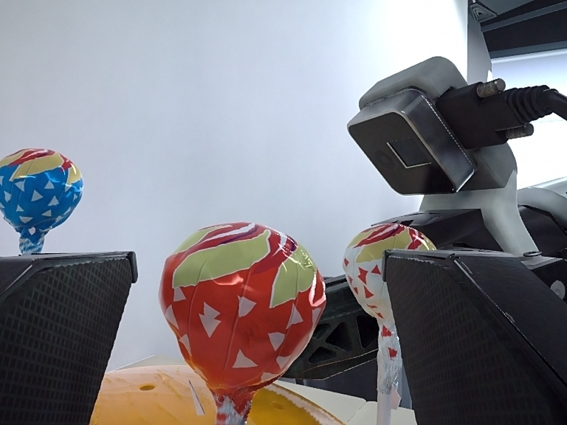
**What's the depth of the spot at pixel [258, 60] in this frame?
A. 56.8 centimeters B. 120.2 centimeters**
B

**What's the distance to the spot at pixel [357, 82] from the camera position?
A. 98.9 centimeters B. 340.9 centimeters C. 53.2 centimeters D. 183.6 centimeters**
D

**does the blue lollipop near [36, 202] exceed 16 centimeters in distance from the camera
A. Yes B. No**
B

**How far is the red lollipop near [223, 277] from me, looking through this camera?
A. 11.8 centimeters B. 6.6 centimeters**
B

